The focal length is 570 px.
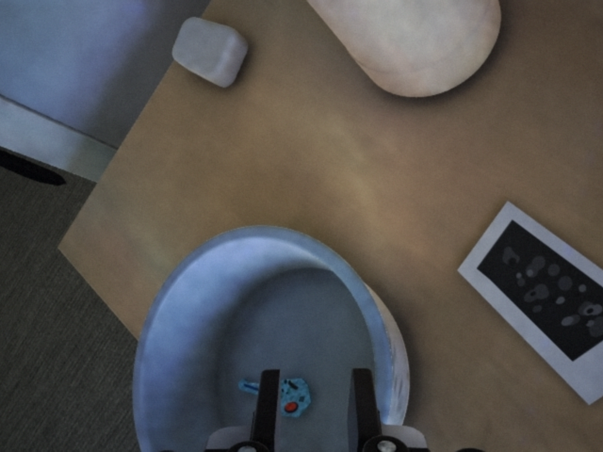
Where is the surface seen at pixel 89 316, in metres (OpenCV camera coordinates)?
(-0.573, 0.245, 1.552)

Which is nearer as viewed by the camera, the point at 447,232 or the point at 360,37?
the point at 360,37

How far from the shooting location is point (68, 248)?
1.649 feet

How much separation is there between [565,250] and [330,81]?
198 millimetres

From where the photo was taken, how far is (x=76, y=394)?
59.35 inches

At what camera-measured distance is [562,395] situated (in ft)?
0.96

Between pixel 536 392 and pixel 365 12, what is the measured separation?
0.21m

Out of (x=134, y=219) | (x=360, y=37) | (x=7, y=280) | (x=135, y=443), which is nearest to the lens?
(x=360, y=37)

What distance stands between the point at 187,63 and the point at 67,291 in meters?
1.33

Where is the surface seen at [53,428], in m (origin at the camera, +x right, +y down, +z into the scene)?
(-0.655, 0.536, 1.520)

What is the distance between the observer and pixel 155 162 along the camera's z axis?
475 millimetres

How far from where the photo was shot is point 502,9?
0.36 metres

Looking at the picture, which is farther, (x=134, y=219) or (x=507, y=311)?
(x=134, y=219)

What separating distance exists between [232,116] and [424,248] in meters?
0.19

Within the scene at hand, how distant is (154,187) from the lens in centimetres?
46.9

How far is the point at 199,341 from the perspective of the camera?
14.77 inches

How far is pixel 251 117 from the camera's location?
437mm
